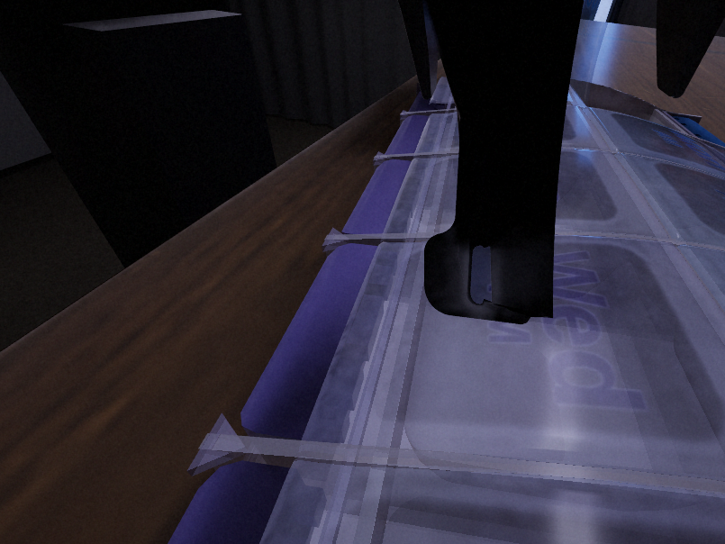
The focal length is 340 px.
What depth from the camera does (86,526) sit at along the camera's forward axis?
55mm

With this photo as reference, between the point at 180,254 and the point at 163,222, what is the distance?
361 millimetres

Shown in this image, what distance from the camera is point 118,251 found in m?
0.50

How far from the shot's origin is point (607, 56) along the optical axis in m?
0.24

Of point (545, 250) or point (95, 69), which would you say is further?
point (95, 69)

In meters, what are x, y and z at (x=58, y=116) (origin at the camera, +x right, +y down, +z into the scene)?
(-0.260, -0.149, 0.362)

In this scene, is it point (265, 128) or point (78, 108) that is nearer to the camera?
point (78, 108)

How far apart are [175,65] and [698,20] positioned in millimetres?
374

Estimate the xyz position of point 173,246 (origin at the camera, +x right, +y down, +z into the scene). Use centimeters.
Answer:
(-3.9, -0.8, 9.0)

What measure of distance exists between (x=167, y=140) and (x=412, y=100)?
268 millimetres

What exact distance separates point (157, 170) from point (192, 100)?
0.07 metres

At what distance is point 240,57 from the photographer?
368 mm

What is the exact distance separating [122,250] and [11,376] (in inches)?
18.89

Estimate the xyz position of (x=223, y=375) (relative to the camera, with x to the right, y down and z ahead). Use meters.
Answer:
(-0.020, 0.015, 0.066)

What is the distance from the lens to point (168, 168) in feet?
1.16

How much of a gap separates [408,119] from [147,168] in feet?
1.09

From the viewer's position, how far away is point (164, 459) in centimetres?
5.9

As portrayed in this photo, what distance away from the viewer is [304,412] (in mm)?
42

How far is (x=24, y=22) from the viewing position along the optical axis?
268 millimetres

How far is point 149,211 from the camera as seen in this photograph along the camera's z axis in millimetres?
407

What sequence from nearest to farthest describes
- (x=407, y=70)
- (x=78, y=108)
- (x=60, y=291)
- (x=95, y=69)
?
(x=95, y=69), (x=78, y=108), (x=60, y=291), (x=407, y=70)

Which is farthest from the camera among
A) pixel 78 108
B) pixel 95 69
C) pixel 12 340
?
pixel 12 340
